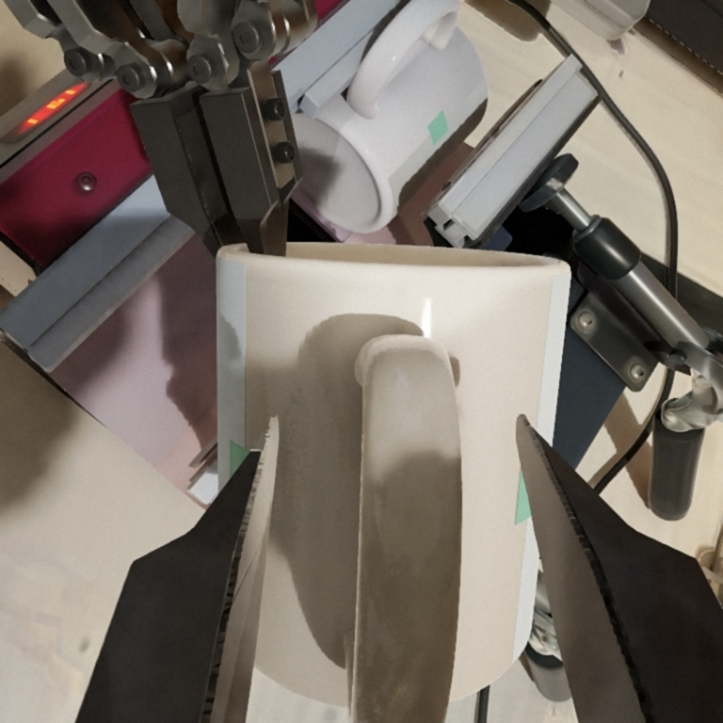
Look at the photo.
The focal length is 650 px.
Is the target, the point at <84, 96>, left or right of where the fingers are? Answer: Left.
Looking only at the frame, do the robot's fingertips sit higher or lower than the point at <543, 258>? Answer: Lower.
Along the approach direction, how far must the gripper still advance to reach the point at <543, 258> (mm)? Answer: 71 mm.
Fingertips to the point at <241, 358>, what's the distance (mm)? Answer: Roughly 47 mm.
